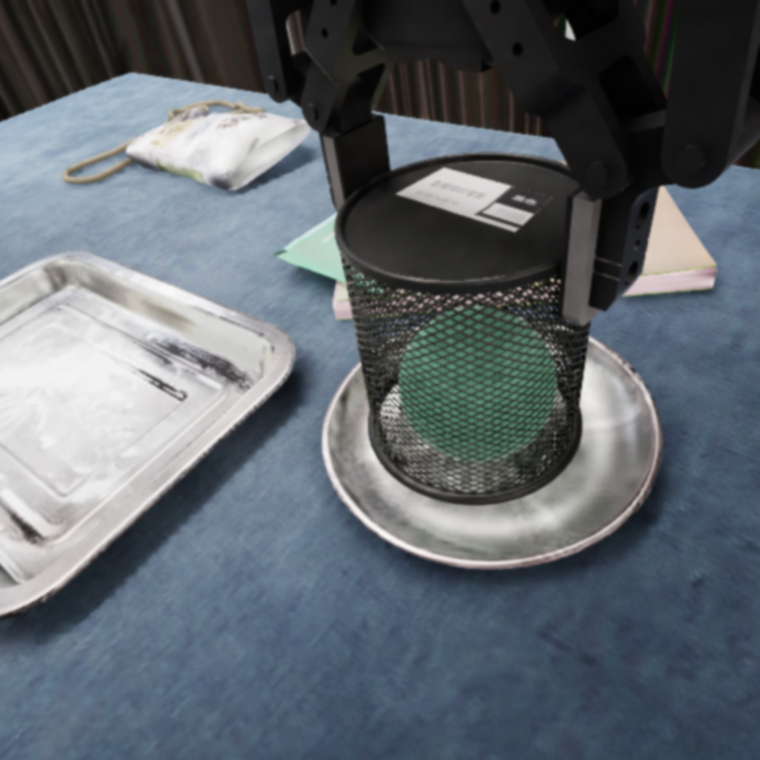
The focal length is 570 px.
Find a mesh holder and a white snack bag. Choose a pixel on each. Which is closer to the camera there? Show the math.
Mesh holder: pixel (453, 240), depth ≈ 16.5 cm
White snack bag: pixel (219, 145), depth ≈ 47.5 cm
Comparison: 16.5 < 47.5
Closer to the camera: mesh holder
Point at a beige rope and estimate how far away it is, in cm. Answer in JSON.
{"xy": [90, 180], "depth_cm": 54.2}
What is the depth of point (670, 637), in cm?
18.1
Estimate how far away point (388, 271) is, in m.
0.153
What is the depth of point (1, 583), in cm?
22.8
